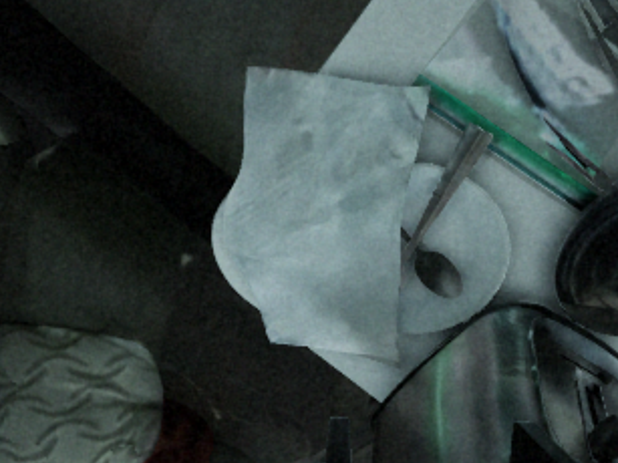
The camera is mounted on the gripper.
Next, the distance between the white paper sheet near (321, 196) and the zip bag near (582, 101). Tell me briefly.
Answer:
Close to 19.7 centimeters.
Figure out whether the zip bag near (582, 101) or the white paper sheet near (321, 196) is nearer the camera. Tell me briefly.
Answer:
It's the zip bag.
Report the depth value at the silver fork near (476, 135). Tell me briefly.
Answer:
The silver fork near (476, 135) sits about 34.8 centimeters away.
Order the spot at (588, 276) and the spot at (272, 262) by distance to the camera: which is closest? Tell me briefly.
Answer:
The spot at (588, 276) is closer to the camera.
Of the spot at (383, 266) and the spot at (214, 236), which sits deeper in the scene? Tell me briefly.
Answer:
The spot at (214, 236) is further away.
